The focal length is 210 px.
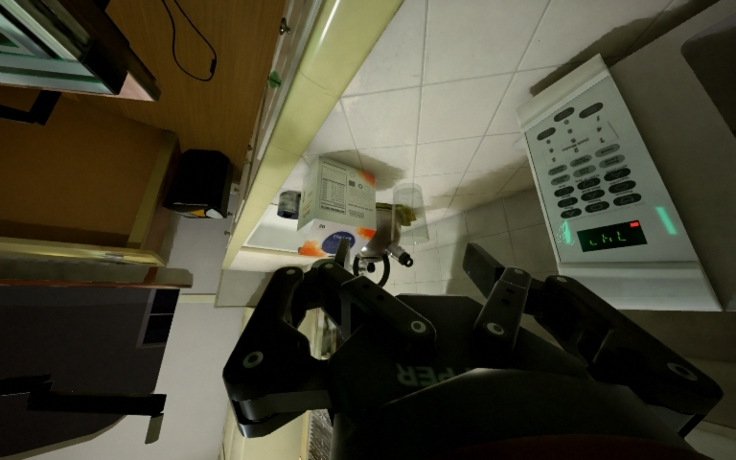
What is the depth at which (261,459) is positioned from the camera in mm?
1169

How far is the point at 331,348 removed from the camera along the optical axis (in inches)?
56.86

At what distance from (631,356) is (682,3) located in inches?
13.63

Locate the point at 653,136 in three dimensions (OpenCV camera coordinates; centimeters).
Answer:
(25.7, -8.4, 19.3)

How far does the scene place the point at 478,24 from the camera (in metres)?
0.211

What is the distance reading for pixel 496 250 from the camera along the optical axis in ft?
1.868

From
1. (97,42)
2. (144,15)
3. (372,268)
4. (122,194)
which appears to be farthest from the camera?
(122,194)

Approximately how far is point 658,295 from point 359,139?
37.0cm

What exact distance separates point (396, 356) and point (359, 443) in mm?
29

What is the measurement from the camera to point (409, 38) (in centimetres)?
22.2

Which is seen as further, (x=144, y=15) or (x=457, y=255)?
(x=144, y=15)

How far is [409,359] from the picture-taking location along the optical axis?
66 millimetres

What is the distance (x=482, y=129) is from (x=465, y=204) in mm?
304

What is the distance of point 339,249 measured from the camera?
0.135 metres

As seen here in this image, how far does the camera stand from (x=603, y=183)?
0.643 feet

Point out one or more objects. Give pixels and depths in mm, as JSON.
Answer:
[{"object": "tea box", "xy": [332, 200], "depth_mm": 394}, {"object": "clear drinking glass", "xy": [414, 233], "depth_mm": 449}, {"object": "waste bin", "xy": [208, 181], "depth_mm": 1627}]

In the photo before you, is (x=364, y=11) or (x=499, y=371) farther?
(x=364, y=11)

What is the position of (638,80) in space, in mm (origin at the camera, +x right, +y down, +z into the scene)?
(261, -143, 205)
